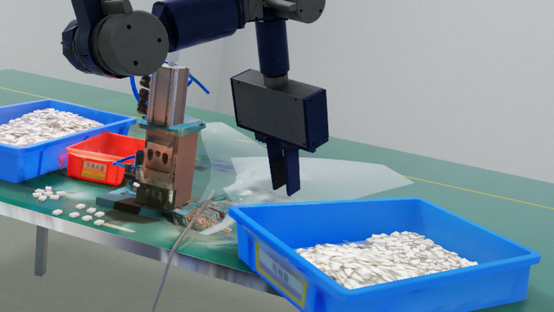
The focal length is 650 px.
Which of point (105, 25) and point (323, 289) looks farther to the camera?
point (323, 289)

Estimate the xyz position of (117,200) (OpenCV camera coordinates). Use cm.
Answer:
(-29.1, 8.1, 119.3)

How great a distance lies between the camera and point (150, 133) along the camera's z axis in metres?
1.157

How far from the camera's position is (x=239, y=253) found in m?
1.051

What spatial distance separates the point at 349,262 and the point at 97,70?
537 mm

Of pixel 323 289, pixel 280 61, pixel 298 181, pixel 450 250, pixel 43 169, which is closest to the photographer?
pixel 323 289

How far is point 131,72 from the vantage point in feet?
2.053

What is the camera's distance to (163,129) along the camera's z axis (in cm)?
113.3

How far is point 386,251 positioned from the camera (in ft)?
3.747

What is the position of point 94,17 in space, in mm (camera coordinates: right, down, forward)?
(-179, -135, 641)

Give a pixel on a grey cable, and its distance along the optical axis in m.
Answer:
(164,275), 1.023 m

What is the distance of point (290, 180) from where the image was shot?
1.017 meters

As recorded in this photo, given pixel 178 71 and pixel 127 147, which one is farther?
pixel 127 147

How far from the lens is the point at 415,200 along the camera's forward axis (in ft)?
4.129

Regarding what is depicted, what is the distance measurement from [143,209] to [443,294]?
0.544 metres

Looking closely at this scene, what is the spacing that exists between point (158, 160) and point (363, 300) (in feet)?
1.587

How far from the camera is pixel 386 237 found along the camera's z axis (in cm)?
120.4

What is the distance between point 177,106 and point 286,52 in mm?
291
